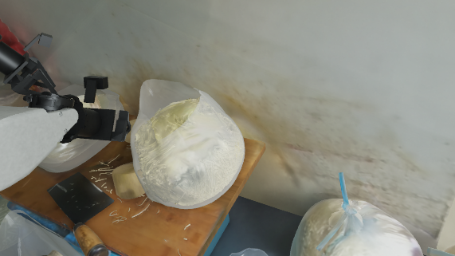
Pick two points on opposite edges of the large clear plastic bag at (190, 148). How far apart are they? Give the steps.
Actual size ≈ 23.0 cm
Opposite edges: (130, 134), (243, 160)
Apparent size = sqrt((243 - 130)^2 + (160 - 134)^2) = 116 px
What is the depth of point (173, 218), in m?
0.543
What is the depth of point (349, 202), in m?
0.559
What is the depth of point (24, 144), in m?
0.387
